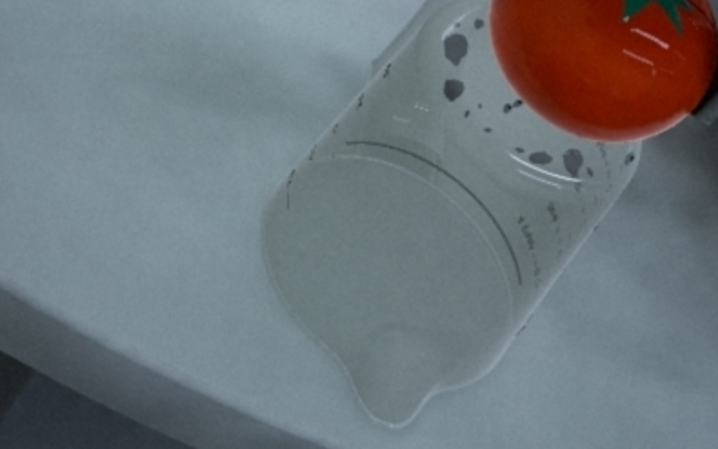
What distance is the toy tomato at pixel (564, 17) from the camera at in inches?

19.4

Is the spot at pixel (269, 326) less than 50in from the camera? Reply YES or NO.

YES

i need the depth for the spot at pixel (269, 379)
Answer in inches.

21.7

Need depth of the spot at pixel (284, 311) from the camera. Answer in inches.

22.3

Work out how far the spot at pixel (371, 440) is from the camera's viewpoint. Answer in inches.

21.8

how far between the toy tomato at pixel (564, 17) and the spot at pixel (284, 311)
Answer in inches.

4.9

